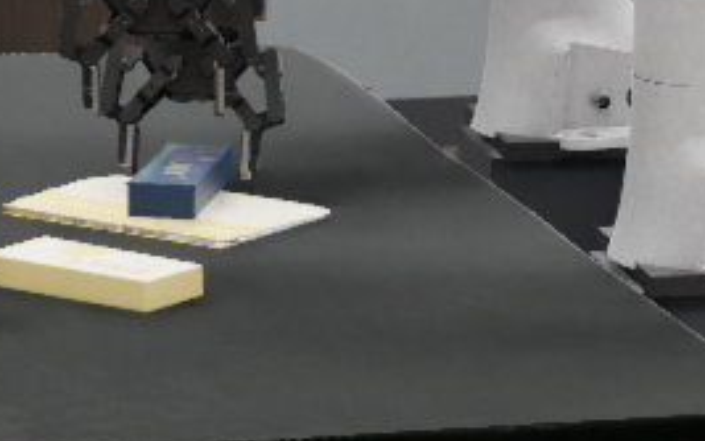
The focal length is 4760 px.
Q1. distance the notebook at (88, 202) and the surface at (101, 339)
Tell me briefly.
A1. Roughly 1.4 feet.

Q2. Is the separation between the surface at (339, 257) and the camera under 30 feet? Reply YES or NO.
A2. YES

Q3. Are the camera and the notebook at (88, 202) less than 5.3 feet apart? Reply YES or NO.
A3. NO

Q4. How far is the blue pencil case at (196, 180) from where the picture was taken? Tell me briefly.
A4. Looks like 12.2 feet.

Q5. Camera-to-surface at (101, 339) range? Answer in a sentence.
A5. I'd say 11.0 feet.

